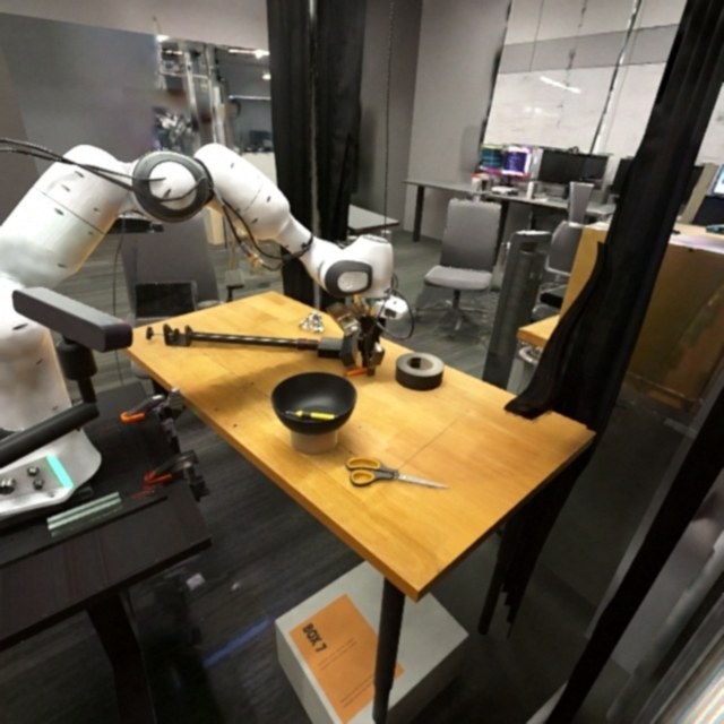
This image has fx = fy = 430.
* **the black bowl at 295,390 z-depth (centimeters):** 92
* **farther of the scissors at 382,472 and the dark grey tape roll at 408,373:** dark grey tape roll
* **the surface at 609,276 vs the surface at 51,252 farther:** surface at 609,276
